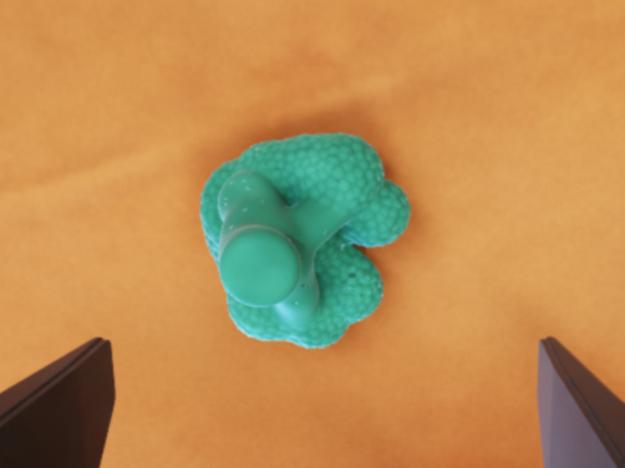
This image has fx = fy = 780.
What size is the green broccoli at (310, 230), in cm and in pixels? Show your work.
Actual size: about 5.1 cm
Endpoints: (281, 139), (343, 334)
Size in pixels = sqrt((343 - 281)^2 + (334 - 139)^2) = 205 px
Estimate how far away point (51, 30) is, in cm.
18.0
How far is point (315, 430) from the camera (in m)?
0.238
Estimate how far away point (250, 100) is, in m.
0.190
